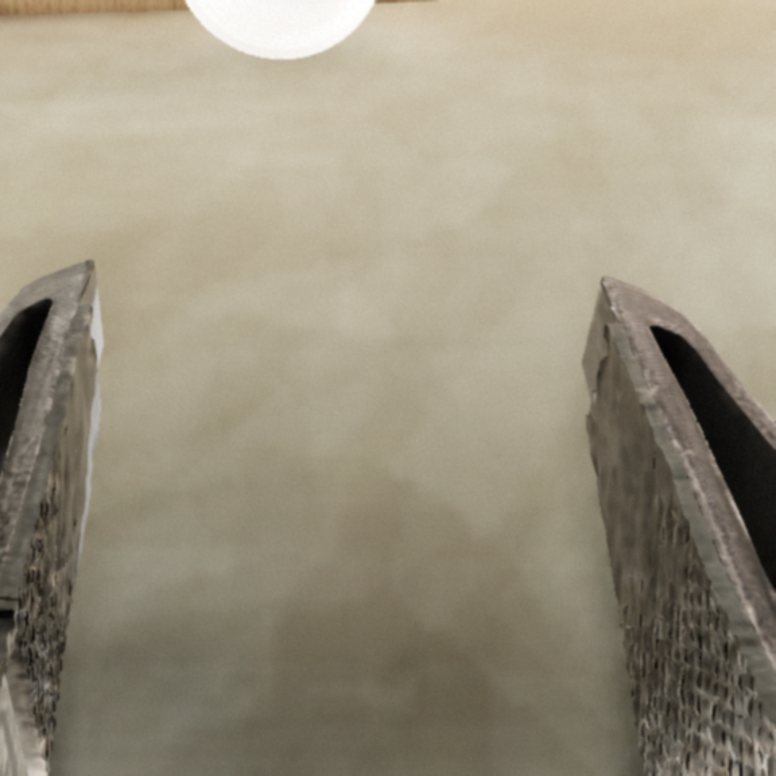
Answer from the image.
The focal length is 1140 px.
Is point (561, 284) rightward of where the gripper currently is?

yes

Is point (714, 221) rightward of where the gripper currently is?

yes

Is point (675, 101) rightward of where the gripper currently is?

yes

